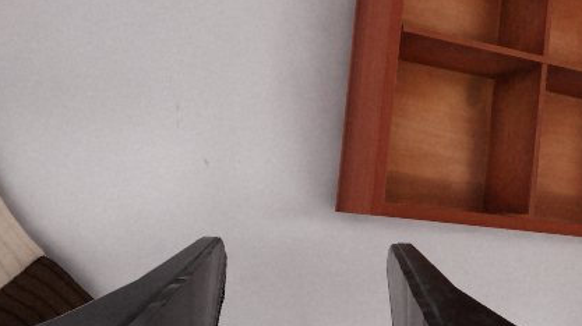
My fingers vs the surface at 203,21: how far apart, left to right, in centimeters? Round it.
left 6 cm
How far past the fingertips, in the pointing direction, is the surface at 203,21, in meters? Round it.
0.16 m
